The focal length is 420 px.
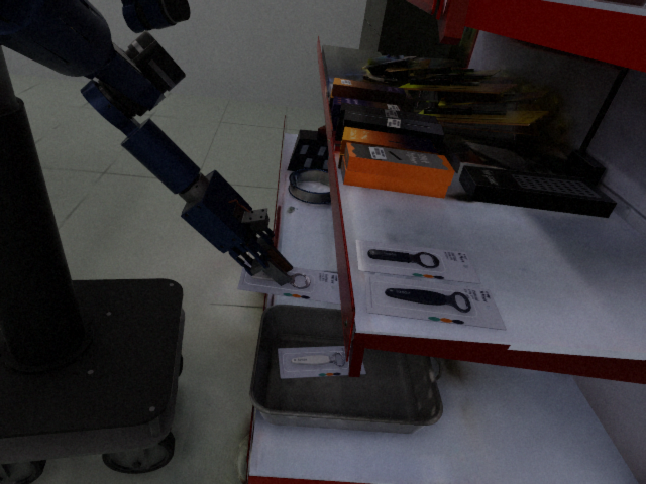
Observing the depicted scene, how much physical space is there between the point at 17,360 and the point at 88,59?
945 millimetres

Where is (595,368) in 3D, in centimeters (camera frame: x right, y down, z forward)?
(32.0, 14.9, 49.8)

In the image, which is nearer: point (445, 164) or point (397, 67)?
point (445, 164)

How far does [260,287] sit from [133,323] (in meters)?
0.652

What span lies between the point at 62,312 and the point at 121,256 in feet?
3.473

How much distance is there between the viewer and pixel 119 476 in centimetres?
118.0

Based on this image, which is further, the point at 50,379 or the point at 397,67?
the point at 397,67

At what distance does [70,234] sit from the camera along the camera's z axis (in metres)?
2.037

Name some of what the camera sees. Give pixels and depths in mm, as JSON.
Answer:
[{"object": "grey basket", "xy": [405, 406], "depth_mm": 745}, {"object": "black opener card", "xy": [395, 289], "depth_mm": 504}, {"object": "black grater box", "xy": [530, 196], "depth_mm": 739}, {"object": "white bottle opener", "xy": [316, 357], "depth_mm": 800}, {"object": "stove lighter box", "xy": [355, 153], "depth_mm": 717}]

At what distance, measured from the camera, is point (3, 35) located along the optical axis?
0.786ft

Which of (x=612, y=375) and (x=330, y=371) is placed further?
(x=330, y=371)

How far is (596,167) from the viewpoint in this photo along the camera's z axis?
0.806 m

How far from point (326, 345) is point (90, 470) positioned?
0.861 metres

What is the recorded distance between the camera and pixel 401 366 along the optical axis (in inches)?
32.22

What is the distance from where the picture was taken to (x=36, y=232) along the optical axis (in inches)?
32.63

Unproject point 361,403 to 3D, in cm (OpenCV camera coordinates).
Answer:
(6.8, 28.3, 73.9)

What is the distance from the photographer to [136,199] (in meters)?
2.373

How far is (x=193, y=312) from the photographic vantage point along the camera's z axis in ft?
5.659
